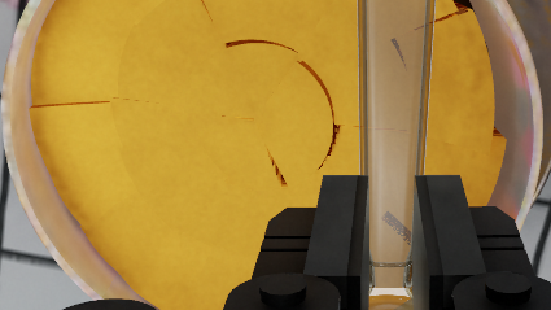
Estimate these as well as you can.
Operator: side-to-side offset of the bowl near [30, 164] from fingertips
[cm]
Robot: Left 7.9 cm
Operator: What's the forward offset of the bowl near [30, 164] from the fingertips along the tool axis in cm?
Robot: Around 8.4 cm
